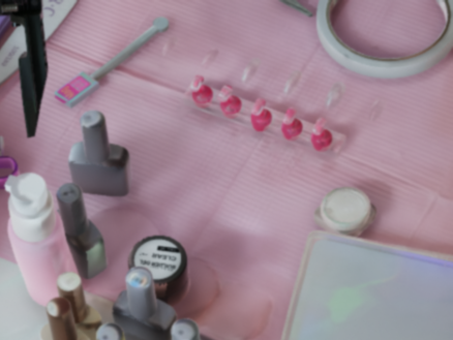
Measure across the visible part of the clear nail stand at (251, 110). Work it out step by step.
True span: about 10.9 cm
Endpoints: (187, 87), (345, 144)
Span in the image = sqrt((345 - 187)^2 + (144 - 87)^2) = 168 px
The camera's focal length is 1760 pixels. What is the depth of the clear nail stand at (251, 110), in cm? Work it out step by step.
Distance = focal length * true span / span in the image = 1760 * 10.9 / 168 = 114.2 cm
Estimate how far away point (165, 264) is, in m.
1.069
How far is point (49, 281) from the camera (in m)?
1.060
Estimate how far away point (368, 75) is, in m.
1.178
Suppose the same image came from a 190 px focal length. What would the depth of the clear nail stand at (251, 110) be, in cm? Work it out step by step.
Distance = focal length * true span / span in the image = 190 * 10.9 / 168 = 12.3 cm
